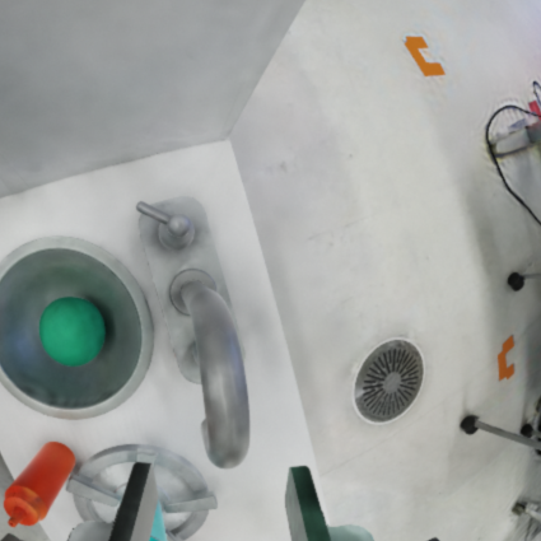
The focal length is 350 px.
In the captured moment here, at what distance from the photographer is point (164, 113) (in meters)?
0.208

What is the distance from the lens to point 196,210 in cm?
28.2

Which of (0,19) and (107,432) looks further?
(107,432)

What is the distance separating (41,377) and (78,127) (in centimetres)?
24.2

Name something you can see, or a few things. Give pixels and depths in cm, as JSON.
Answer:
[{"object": "red ketchup bottle", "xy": [38, 474], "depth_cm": 20.2}, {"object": "green ball", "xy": [80, 344], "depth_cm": 27.2}, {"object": "faucet spout", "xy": [215, 383], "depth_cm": 14.0}, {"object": "faucet handle", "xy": [169, 236], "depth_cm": 24.4}]

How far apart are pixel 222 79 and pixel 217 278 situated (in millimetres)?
157

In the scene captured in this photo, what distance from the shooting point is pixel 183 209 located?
0.278m

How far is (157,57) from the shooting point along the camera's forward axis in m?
0.139

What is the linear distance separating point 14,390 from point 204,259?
213 mm

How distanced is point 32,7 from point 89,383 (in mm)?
316

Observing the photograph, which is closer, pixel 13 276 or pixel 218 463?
pixel 218 463

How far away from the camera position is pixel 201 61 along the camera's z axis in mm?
157

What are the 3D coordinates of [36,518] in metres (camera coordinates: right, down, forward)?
(-0.156, 0.185, 0.170)

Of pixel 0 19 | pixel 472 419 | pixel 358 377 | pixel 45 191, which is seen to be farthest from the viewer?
pixel 472 419

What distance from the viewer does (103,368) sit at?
312 mm

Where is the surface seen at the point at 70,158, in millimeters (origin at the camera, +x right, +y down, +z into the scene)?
(-148, -82, 224)

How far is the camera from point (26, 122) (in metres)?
0.147

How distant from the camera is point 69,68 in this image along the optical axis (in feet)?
0.389
